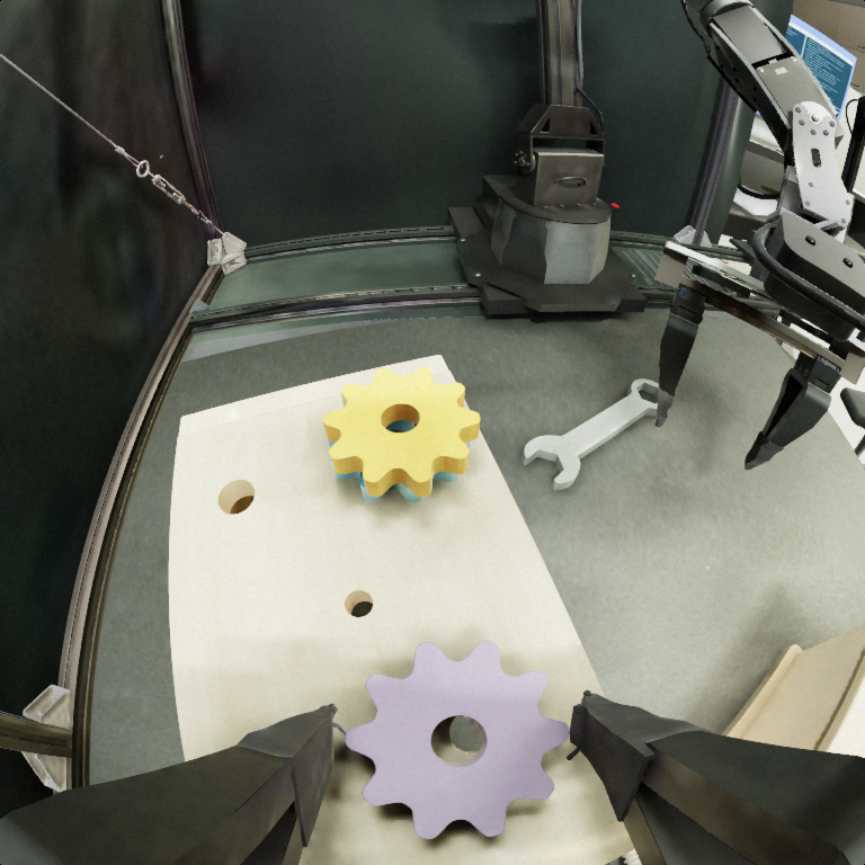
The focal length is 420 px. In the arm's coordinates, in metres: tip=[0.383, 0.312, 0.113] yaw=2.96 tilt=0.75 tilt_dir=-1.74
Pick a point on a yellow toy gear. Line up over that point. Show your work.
Yellow toy gear: pixel (439, 426)
Spot straight below the gripper: (445, 725)
Gap right in the picture ≈ -0.004 m
Gap up in the picture ≈ 0.093 m
Picture right, in the arm's axes = (cos(yaw), sin(yaw)) = (cos(2.96), sin(2.96)) = (-0.984, 0.181)
Picture up, in the arm's axes = (-sin(yaw), cos(yaw)) = (-0.181, -0.984)
Move = gap right · picture right + gap up · picture up = -0.004 · (-0.984, 0.181) + 0.093 · (-0.181, -0.984) = (-0.013, -0.092) m
Goal = tip + move = (0.383, 0.312) + (-0.013, -0.092) = (0.370, 0.220) m
Length of the move = √((-0.013)² + (-0.092)²) = 0.093 m
Lined up before the move (within 0.02 m)? 0.093 ≥ 0.02, so no
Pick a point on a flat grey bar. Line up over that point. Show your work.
Flat grey bar: pixel (569, 453)
Spot straight below the gripper: (445, 725)
Gap right in the picture ≈ 0.094 m
Gap up in the picture ≈ 0.182 m
Picture right, in the arm's axes = (cos(yaw), sin(yaw)) = (cos(2.96), sin(2.96)) = (-0.984, 0.181)
Picture up, in the arm's axes = (-sin(yaw), cos(yaw)) = (-0.181, -0.984)
Move = gap right · picture right + gap up · picture up = 0.094 · (-0.984, 0.181) + 0.182 · (-0.181, -0.984) = (-0.125, -0.162) m
Goal = tip + move = (0.383, 0.312) + (-0.125, -0.162) = (0.258, 0.150) m
Length of the move = √((-0.125)² + (-0.162)²) = 0.205 m
Lined up before the move (within 0.02 m)? 0.205 ≥ 0.02, so no
